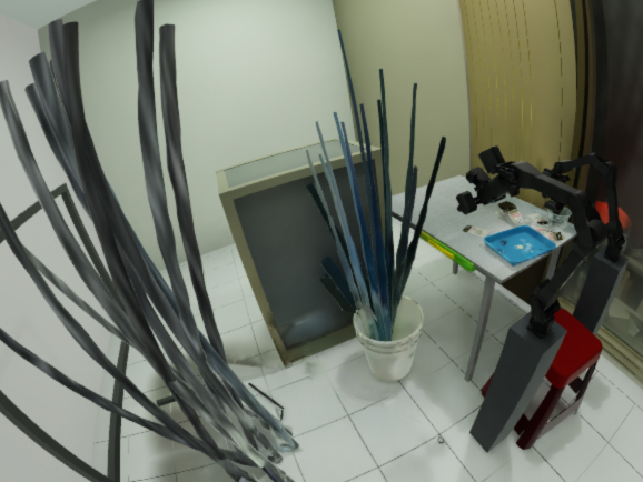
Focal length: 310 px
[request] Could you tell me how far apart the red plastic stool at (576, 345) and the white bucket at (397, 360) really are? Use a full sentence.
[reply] The distance separating the red plastic stool at (576, 345) and the white bucket at (397, 360) is roughly 82.9 cm.
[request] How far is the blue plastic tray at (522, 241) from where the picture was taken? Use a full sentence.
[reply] From where the picture was taken, the blue plastic tray at (522, 241) is about 112.0 cm away.
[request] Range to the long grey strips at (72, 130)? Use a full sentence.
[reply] In this image, the depth of the long grey strips at (72, 130) is roughly 39.1 cm.
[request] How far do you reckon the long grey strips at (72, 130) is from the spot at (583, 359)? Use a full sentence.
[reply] The real-world distance between the long grey strips at (72, 130) and the spot at (583, 359) is approximately 162.5 cm.
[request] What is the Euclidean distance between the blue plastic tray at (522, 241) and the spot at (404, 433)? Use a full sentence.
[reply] As the crow flies, the blue plastic tray at (522, 241) to the spot at (404, 433) is 102.6 cm.
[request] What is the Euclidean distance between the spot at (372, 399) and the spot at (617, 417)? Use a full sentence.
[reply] Going straight from the spot at (372, 399) to the spot at (617, 417) covers 137.9 cm.
